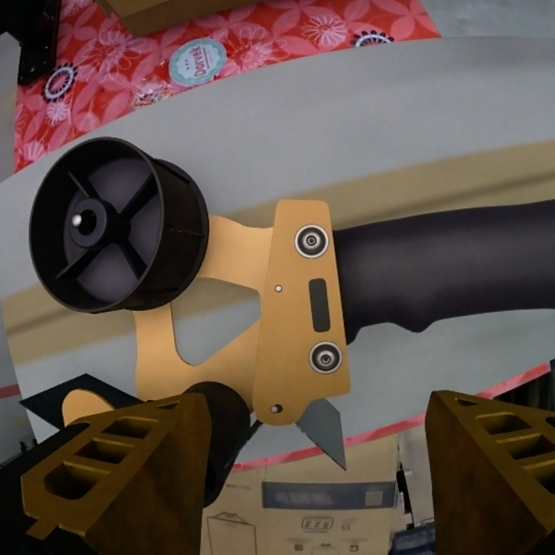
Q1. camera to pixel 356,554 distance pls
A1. 80.4 cm

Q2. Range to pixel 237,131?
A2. 17.7 cm

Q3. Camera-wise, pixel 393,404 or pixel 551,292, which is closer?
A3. pixel 551,292

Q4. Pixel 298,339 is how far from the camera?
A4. 10.4 cm

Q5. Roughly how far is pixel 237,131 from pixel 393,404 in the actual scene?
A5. 16.2 cm

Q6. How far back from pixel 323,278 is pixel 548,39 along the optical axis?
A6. 5.7 cm

